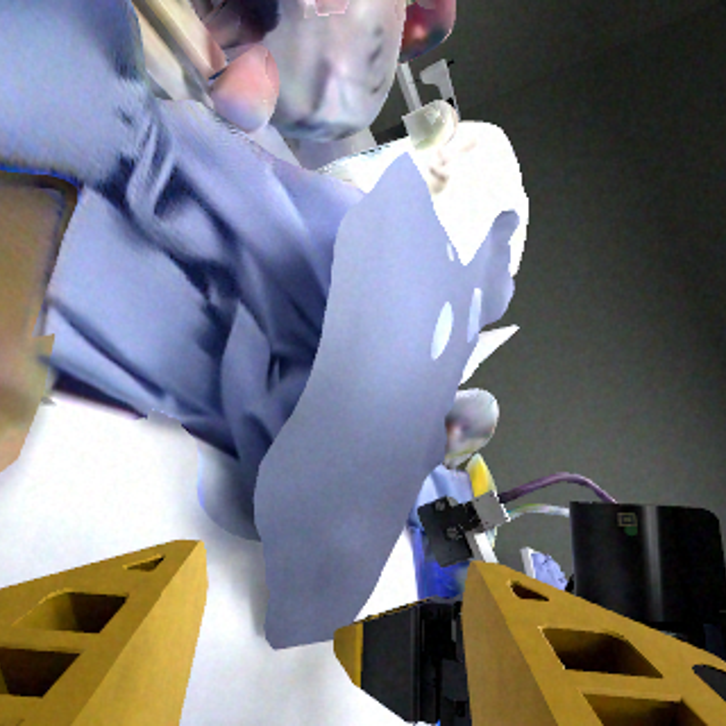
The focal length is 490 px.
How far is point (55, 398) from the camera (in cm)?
22.0
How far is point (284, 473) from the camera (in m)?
0.29
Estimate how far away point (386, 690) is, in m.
0.29
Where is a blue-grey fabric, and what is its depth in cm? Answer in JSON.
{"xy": [375, 391], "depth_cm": 36.7}
